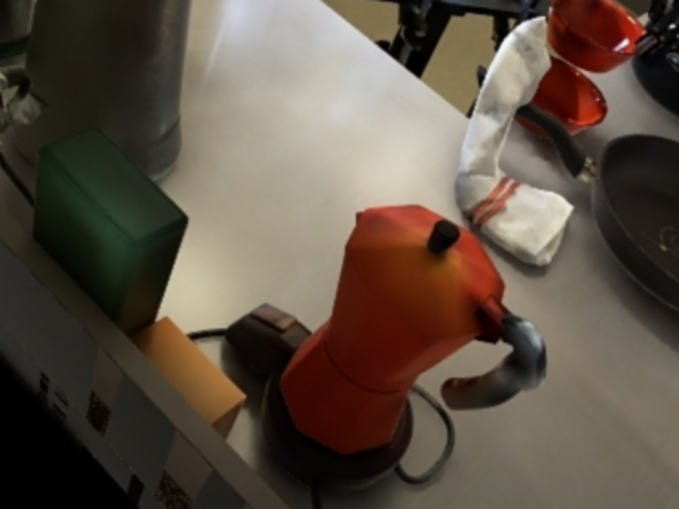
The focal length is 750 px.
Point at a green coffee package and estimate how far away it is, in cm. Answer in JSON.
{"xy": [115, 214], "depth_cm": 46.7}
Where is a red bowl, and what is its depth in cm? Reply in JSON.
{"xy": [590, 33], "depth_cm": 110.9}
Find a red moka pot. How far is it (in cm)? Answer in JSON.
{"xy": [413, 303], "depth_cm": 45.2}
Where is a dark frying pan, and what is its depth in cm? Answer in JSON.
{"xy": [648, 203], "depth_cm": 101.5}
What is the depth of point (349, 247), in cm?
47.0
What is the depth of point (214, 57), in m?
0.916
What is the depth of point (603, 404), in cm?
76.2
